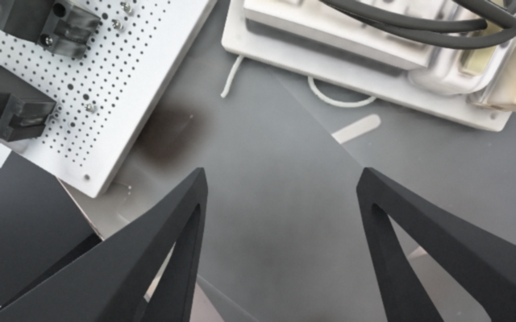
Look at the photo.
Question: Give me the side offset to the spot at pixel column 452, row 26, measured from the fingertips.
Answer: Right: 3.2 inches

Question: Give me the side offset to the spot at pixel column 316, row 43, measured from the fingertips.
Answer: Right: 1.0 inches

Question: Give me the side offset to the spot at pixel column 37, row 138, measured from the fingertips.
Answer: Left: 6.7 inches

